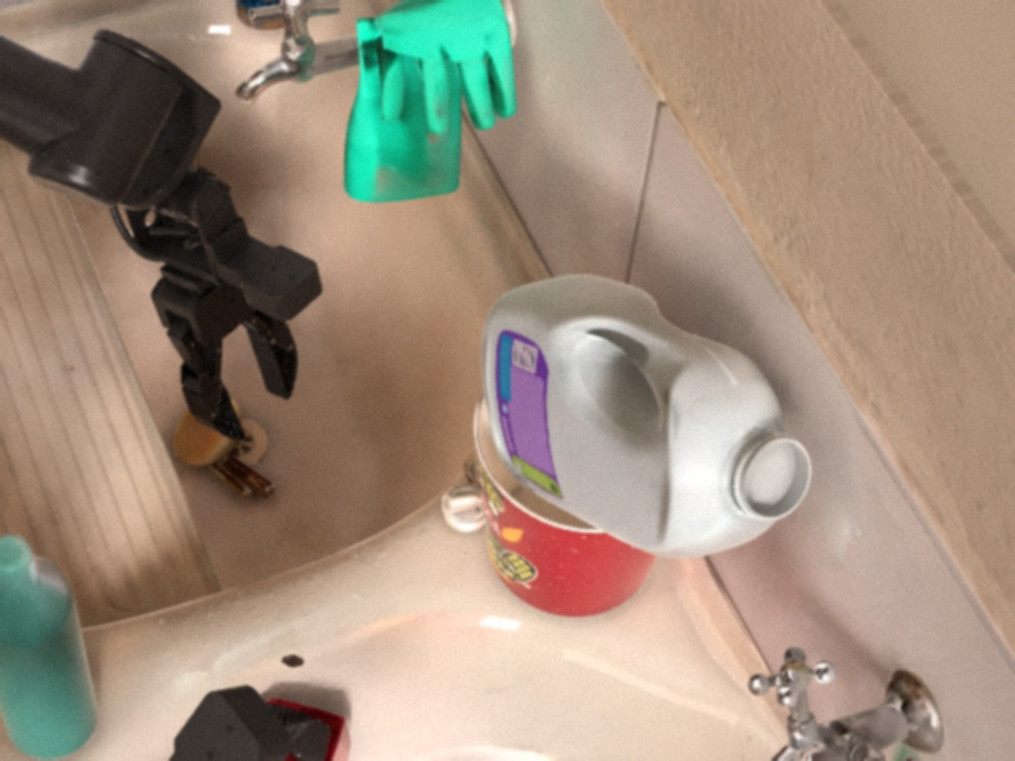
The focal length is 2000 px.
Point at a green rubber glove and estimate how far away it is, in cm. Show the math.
Location: (481, 26)
Opposite edges: (379, 75), (513, 65)
Size in pixels = √((513 - 379)² + (75 - 65)²) = 134 px
Physical size ≈ 10.7 cm
Distance from the camera = focal length × physical size / size in pixels = 2000 × 10.7 / 134 = 159.7 cm
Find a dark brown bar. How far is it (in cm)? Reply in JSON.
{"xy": [230, 474], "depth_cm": 183.4}
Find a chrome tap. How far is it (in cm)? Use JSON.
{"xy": [903, 704], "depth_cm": 120.6}
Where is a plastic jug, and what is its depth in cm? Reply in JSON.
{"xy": [681, 436], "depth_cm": 118.5}
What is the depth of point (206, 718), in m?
1.061
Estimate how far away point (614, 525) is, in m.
1.284
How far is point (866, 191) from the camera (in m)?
1.098
